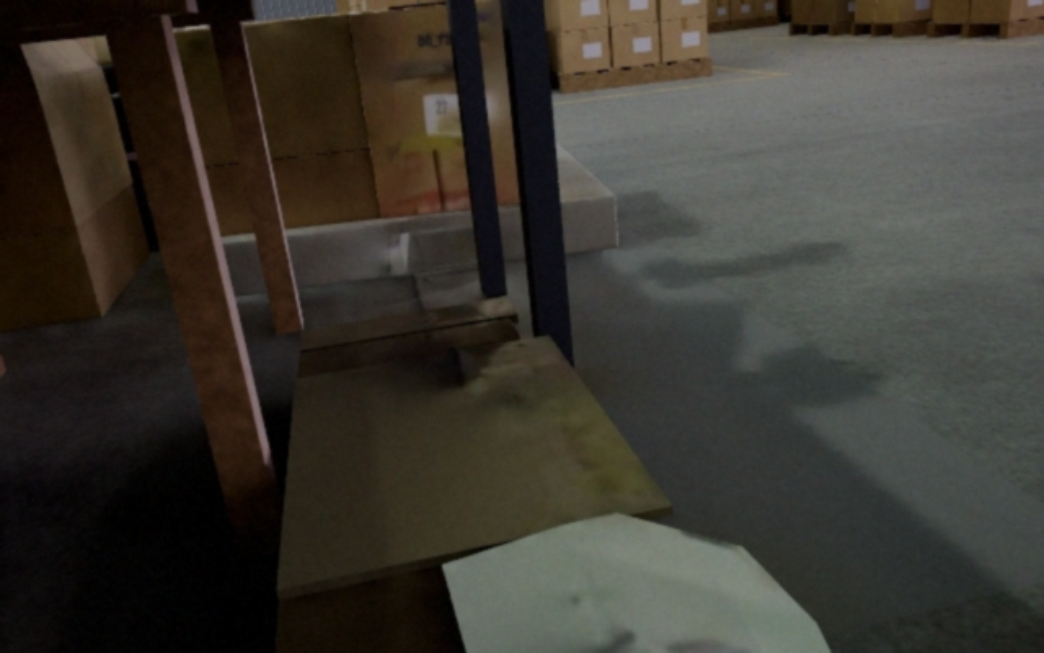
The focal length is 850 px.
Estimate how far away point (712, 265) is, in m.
2.132
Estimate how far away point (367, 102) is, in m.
2.195
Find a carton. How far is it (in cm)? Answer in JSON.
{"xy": [106, 253], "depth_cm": 236.0}
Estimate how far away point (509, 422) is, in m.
1.126
